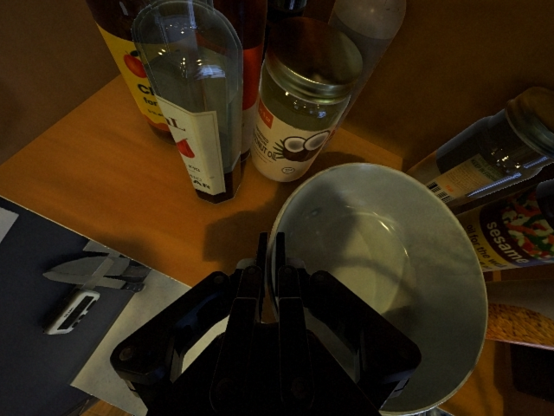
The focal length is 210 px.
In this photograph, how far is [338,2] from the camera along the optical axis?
0.529ft

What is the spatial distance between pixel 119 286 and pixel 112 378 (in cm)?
26.9

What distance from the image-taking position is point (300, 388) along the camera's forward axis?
0.072m

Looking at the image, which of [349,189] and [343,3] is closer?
[343,3]

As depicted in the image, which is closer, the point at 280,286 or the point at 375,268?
the point at 280,286

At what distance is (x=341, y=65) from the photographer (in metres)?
0.146

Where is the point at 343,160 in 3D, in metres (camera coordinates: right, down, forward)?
(0.093, -0.066, 0.294)

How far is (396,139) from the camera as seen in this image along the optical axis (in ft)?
0.969

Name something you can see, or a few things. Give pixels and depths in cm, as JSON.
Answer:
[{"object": "glass jar", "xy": [474, 170], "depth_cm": 20.2}, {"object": "kitchen timer", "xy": [78, 304], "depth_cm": 40.6}, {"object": "knife", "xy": [130, 285], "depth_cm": 57.7}]

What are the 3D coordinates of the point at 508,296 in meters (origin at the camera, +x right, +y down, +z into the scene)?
(0.211, 0.081, 0.188)

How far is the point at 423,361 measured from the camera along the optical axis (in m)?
0.166

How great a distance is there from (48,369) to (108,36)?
0.682m

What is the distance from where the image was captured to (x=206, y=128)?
0.132 meters

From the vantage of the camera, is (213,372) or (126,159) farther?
(126,159)

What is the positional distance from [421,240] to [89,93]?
1.358ft

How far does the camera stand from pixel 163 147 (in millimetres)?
252

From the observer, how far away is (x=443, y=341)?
0.557ft

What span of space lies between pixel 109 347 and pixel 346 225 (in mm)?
758
